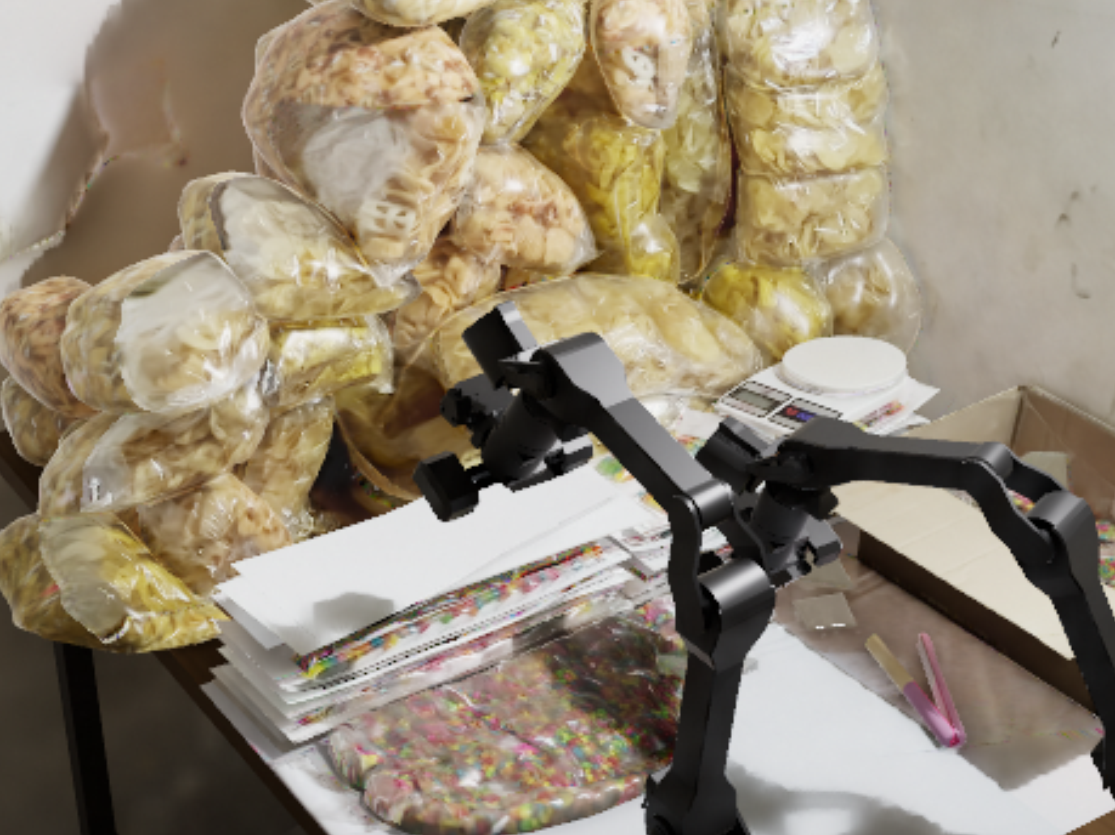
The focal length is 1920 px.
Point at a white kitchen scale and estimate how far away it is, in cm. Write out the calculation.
Position in the image: (824, 384)
Edges: (719, 399), (905, 371)
Size in the image = √((905 − 719)² + (399 − 371)²) = 188 px
Real size ≈ 23.0 cm
Distance from the camera = focal length × real size / size in the image = 1920 × 23.0 / 188 = 234.9 cm
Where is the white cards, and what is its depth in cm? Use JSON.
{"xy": [596, 527], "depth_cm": 217.7}
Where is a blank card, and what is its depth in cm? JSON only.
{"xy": [392, 578], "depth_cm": 207.3}
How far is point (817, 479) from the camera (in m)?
1.924
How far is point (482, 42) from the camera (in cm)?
236.1
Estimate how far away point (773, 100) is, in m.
2.456
